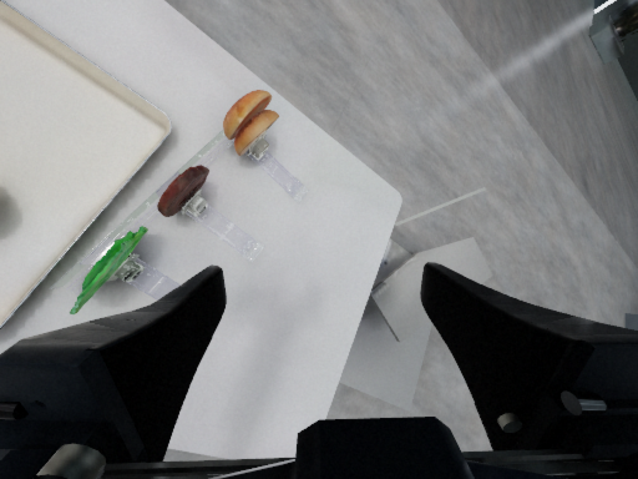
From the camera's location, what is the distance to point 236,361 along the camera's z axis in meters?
0.393

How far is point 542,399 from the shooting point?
6.0 cm

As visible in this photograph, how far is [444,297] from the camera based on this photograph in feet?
0.339

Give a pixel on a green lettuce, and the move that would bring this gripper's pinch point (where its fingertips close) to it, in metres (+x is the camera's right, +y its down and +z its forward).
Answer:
[120, 255], offset (-0.221, -0.005, 0.138)

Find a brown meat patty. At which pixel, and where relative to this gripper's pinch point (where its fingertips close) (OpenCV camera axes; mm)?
(172, 196), offset (-186, -76, 174)

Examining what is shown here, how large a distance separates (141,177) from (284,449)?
1.653 ft

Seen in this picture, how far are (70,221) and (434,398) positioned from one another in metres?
2.011

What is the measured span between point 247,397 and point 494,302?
0.433m

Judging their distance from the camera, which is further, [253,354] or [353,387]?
[353,387]

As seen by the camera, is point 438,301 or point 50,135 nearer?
point 438,301

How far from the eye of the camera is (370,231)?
0.549m

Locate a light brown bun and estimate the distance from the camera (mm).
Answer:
(244, 140), 358 mm

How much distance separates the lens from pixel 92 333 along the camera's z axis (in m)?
0.063

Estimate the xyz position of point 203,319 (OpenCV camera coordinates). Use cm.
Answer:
(-4.9, 3.4, 10.2)

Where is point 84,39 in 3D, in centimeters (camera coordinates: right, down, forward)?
(-34.0, -29.0, 34.6)

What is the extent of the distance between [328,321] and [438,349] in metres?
1.561

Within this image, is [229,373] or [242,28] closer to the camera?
[229,373]

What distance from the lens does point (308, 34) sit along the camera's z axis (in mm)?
1447

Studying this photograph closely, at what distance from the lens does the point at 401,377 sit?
149.0 centimetres

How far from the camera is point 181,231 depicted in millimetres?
377
